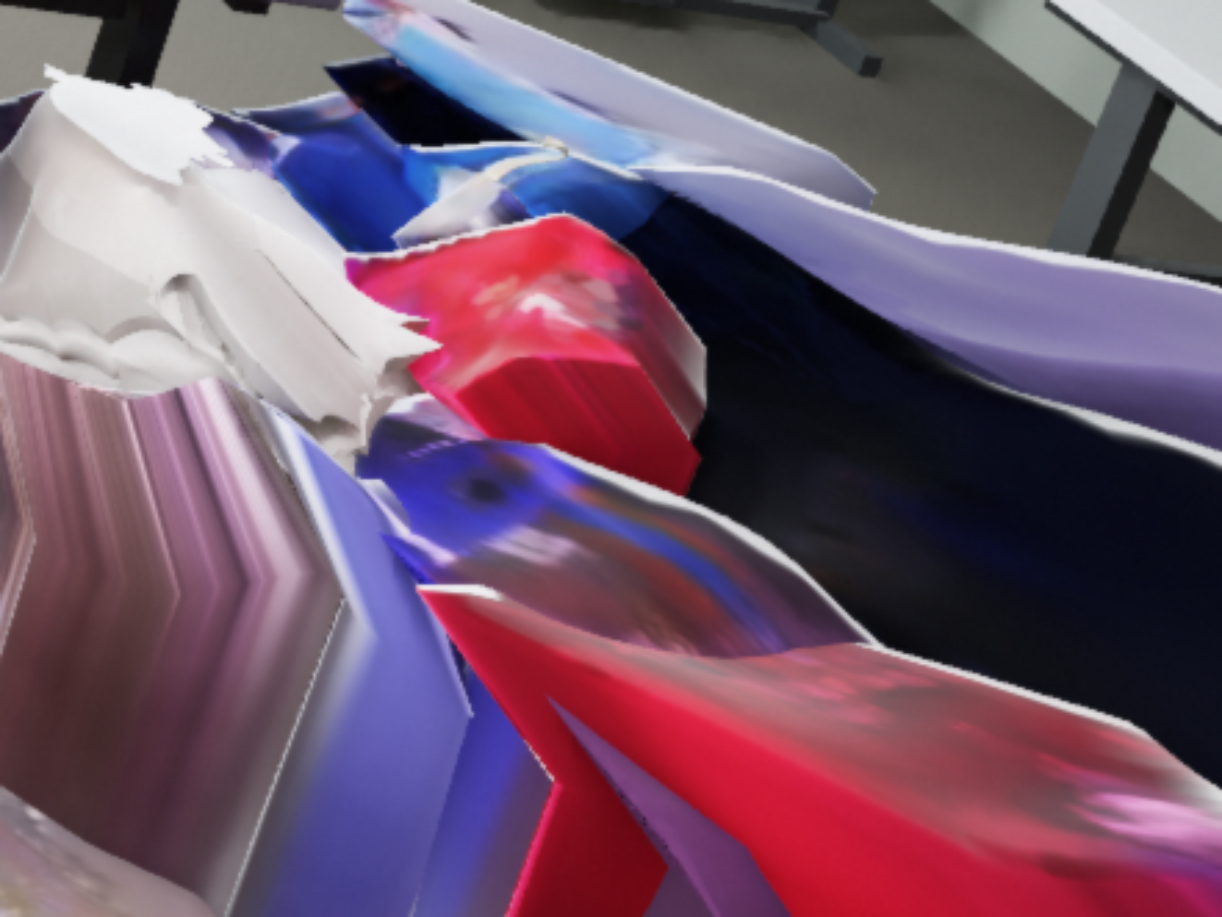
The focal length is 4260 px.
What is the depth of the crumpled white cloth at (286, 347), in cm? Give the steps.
Real span: about 25.7 cm
Edges: (177, 241), (360, 420)
Span in pixels = sqrt((360 - 177)^2 + (420 - 241)^2) = 256 px
Distance = focal length * real span / span in pixels = 4260 * 25.7 / 256 = 427.7 cm
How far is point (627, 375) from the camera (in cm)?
427.5
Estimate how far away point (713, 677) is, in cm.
395.9
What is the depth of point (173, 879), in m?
4.340
